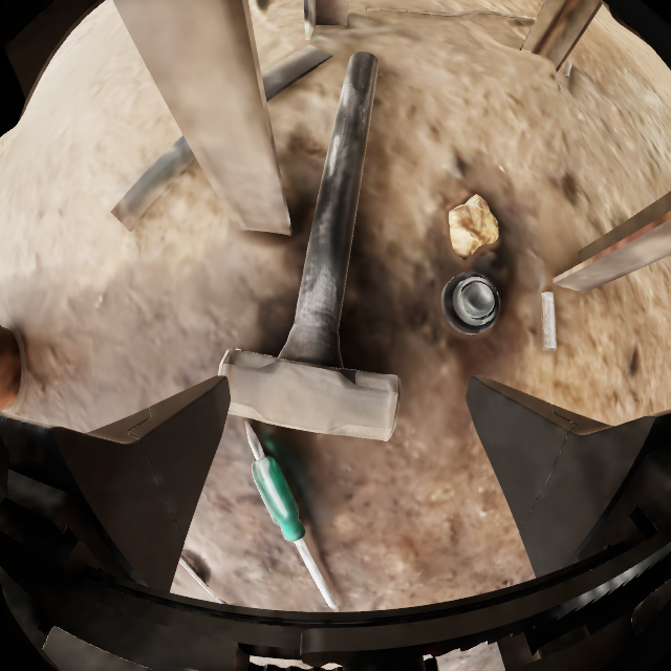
> Distance from camera: which is greater, the hammer @ <321, 376> or the flat steel bar @ <147, 198>?
The flat steel bar.
> Out of the spot at pixel <126, 117> and the green screwdriver @ <272, 488>, which is closer in?
The green screwdriver @ <272, 488>.
> How distant is the short grey rod @ <549, 324> from the spot at pixel <529, 353>? Roughly is fine.
3 cm.
> Find which of the short grey rod @ <549, 324> and the stool @ <233, 116> lies farther from the camera.
The short grey rod.
> What is the direct line distance between the hammer @ <321, 376> and the spot at pixel <126, 117>? Roughly is fine.
31 cm.
> Depth of the loose dusty cable @ <472, 13> from the viewer? Roughly is fine.
22 cm.
> Give the depth of the spot at pixel <529, 353> relative to the camera. Roughly is fine.
21 cm.
> camera to the spot at pixel <74, 360> distance pls
Roughly is fine.
20 cm.
